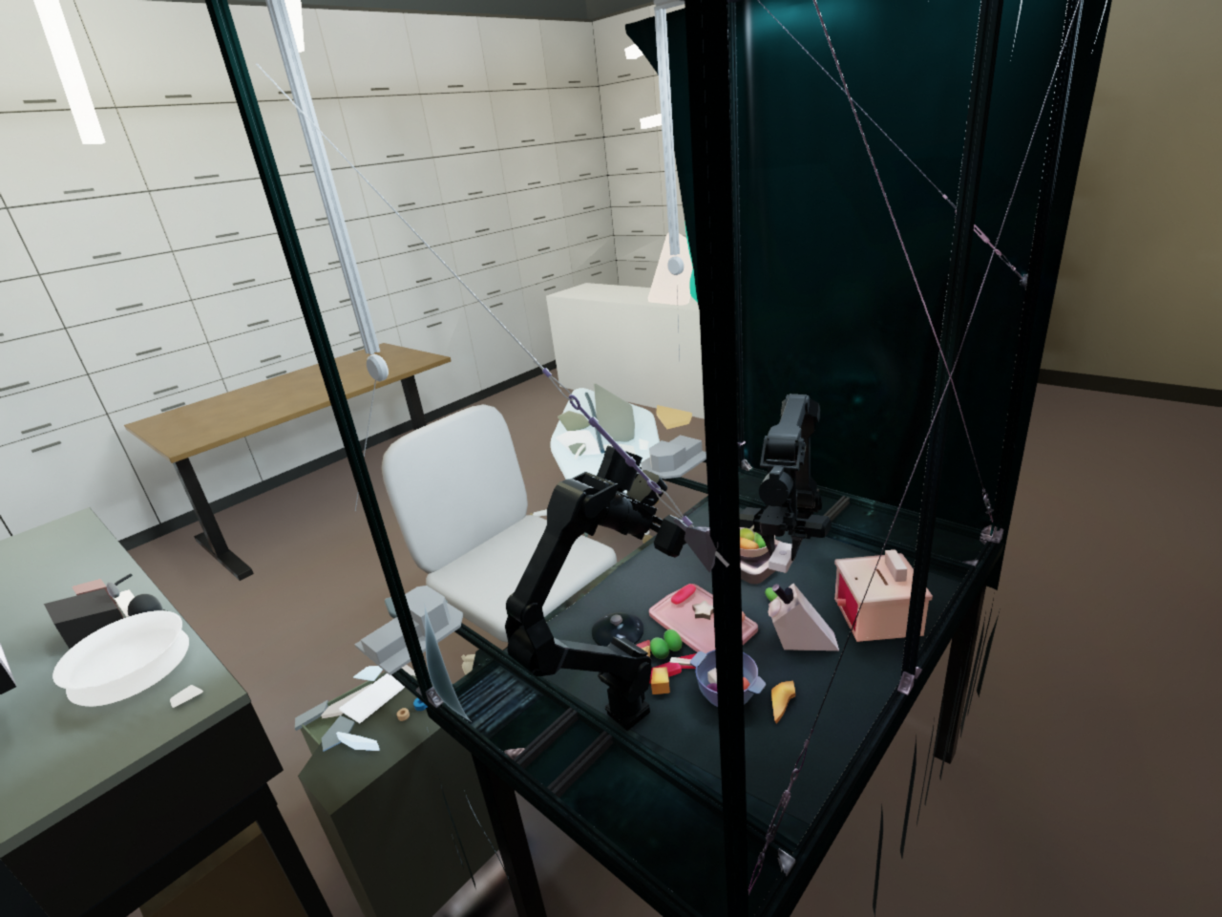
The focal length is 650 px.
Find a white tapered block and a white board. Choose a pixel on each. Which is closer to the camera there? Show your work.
White tapered block: pixel (802, 623), depth ≈ 134.3 cm
White board: pixel (362, 710), depth ≈ 164.3 cm
Depths: 134.3 < 164.3
Closer to the camera: white tapered block
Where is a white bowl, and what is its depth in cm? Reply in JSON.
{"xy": [94, 680], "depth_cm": 126.3}
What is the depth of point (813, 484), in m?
1.67
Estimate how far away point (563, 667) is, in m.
1.07
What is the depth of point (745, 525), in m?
1.39
